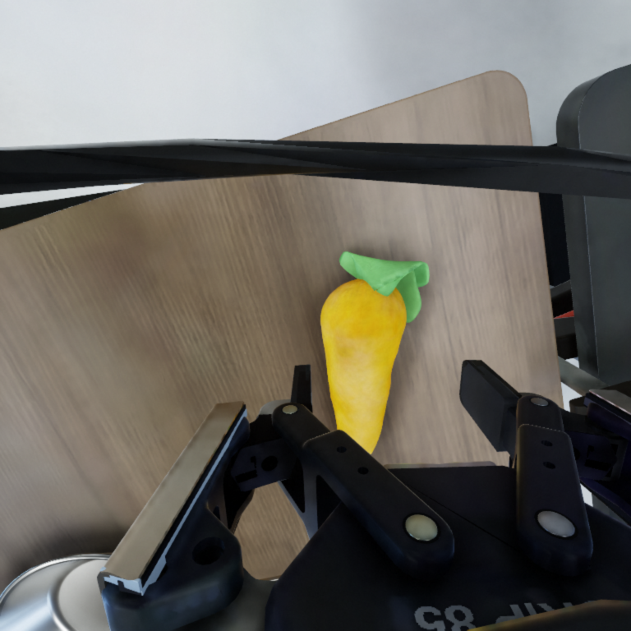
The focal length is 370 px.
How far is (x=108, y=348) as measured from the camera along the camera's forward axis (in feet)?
0.689

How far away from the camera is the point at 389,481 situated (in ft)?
0.265

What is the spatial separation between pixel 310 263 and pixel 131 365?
0.389 ft

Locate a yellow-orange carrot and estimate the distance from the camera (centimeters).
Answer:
[364, 379], 18.1 centimeters

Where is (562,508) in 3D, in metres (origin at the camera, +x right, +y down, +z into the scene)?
(0.048, 0.038, 0.073)

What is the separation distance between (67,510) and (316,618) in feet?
0.830

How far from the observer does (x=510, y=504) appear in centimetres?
8.2

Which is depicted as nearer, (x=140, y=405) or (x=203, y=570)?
(x=203, y=570)

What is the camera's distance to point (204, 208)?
0.191 metres

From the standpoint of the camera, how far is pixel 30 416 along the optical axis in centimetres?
22.0

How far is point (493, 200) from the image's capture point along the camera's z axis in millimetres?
195

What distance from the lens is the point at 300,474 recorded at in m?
0.120

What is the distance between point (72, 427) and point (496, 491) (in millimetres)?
235

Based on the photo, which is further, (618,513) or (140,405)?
(140,405)

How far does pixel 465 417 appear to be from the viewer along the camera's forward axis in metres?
0.232

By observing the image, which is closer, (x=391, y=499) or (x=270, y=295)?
(x=391, y=499)

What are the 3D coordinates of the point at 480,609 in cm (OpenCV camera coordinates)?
(2.7, 4.8, 6.1)
